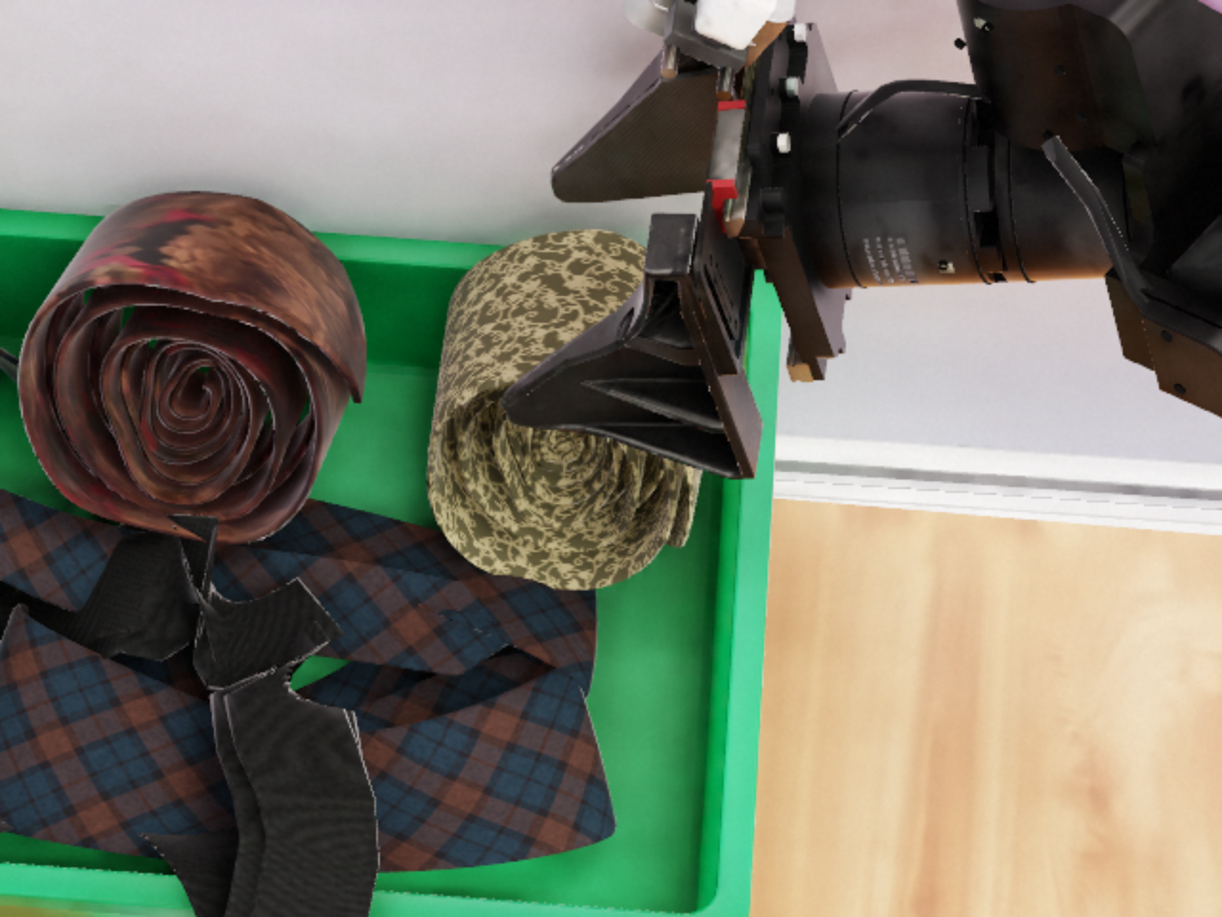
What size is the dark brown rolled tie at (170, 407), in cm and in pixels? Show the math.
True size ≈ 11.7 cm
Opposite edges: (107, 518), (282, 211)
Size in pixels = sqrt((282 - 107)^2 + (518 - 211)^2) = 353 px
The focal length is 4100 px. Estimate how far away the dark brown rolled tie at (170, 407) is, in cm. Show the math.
Distance from the camera = focal length * true size / size in pixels = 4100 * 11.7 / 353 = 135.9 cm
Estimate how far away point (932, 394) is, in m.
1.454
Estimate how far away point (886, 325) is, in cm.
141.5
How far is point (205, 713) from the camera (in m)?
1.325
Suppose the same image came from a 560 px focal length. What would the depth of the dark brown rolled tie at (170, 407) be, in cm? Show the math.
Distance from the camera = focal length * true size / size in pixels = 560 * 11.7 / 353 = 18.6 cm
